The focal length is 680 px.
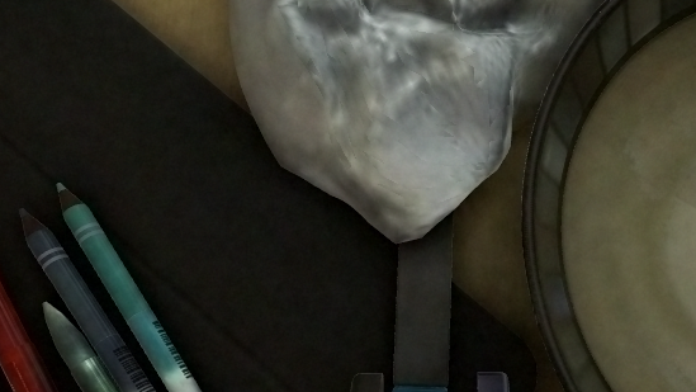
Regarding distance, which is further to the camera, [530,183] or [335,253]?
[335,253]

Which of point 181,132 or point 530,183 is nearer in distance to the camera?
point 530,183

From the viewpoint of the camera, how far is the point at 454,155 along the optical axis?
0.675 feet

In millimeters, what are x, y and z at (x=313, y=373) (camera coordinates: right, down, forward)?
(-11, 60, 229)

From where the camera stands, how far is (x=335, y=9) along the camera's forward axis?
8.15 inches

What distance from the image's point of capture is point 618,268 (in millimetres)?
220

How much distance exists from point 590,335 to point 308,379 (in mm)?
94

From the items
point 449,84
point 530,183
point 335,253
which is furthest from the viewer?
point 335,253

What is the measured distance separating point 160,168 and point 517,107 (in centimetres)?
12.9

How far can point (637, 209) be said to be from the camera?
0.226 metres

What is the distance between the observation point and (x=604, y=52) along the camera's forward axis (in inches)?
7.98

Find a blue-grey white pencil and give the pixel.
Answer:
[119, 359]

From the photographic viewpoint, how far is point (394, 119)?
0.203m

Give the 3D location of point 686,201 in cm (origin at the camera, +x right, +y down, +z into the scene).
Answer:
(12.2, 0.2, 23.0)

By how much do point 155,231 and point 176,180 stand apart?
0.75 inches

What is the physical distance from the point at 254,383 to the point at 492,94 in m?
0.124

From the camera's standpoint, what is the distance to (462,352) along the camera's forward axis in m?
0.224

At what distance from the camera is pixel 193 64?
27.1 cm
